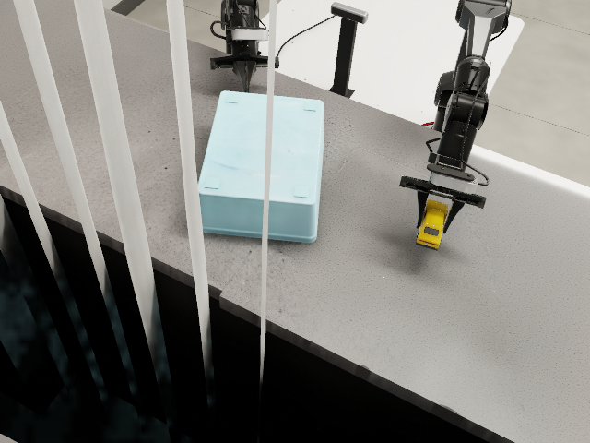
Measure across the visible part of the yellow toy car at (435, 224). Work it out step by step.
Physical size ≈ 4.1 cm
Edge pixels: (421, 221), (443, 227)
Size in the image = √((443 - 421)² + (227 - 221)²) = 23 px
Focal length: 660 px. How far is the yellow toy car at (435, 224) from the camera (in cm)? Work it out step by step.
Distance = focal length · physical size / size in the image = 660 · 4.1 / 23 = 117.7 cm
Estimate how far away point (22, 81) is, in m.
1.526
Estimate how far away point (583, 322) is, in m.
1.178
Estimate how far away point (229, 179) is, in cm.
122.0
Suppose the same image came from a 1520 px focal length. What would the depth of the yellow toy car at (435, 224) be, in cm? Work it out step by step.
Distance = focal length · physical size / size in the image = 1520 · 4.1 / 23 = 271.0 cm
